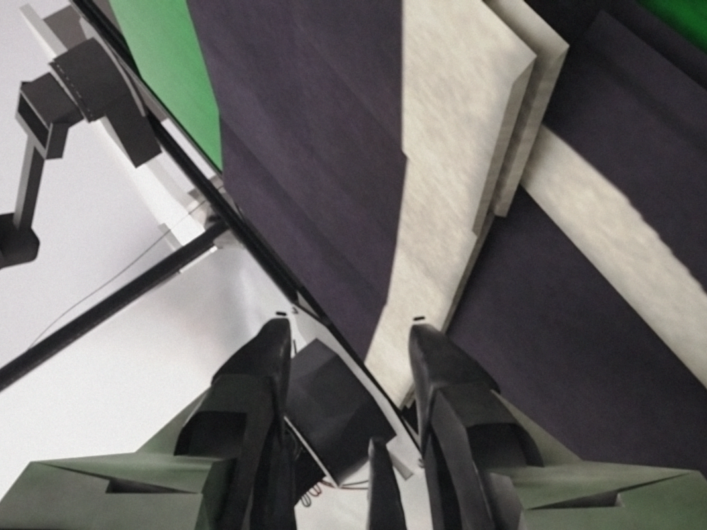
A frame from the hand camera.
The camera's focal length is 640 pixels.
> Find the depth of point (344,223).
0.250 m.
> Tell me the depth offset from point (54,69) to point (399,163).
-0.642 m.
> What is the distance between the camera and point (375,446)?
0.236 m.
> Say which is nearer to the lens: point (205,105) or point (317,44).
Point (317,44).
